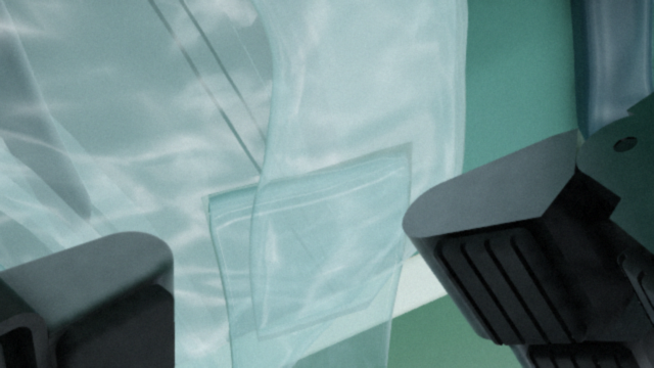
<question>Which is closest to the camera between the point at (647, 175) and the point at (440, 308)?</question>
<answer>the point at (647, 175)</answer>
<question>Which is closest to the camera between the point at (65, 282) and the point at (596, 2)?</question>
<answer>the point at (65, 282)</answer>
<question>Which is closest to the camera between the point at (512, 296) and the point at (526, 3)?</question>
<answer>the point at (512, 296)</answer>
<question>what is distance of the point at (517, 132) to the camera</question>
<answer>244 millimeters</answer>
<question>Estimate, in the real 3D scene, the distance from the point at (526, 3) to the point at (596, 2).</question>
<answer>19 millimeters</answer>
